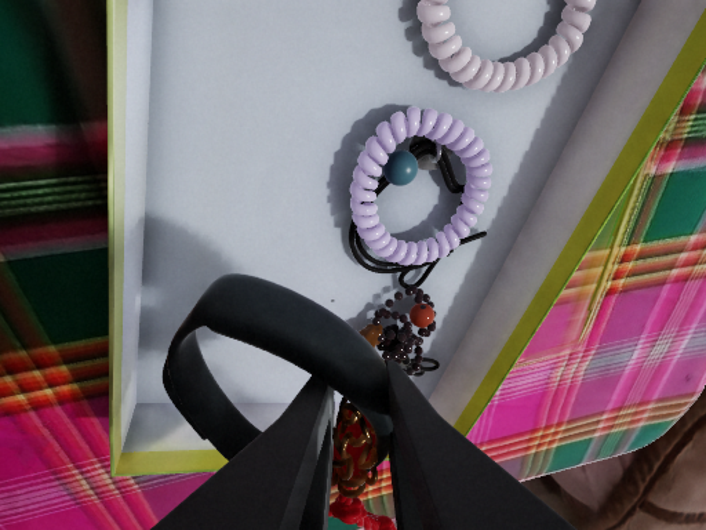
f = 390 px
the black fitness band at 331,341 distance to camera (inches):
3.6
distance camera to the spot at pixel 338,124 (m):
0.130
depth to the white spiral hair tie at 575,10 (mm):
126
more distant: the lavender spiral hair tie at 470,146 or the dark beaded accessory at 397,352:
dark beaded accessory
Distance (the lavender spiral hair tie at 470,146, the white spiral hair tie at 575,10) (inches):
2.1
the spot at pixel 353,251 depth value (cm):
15.3
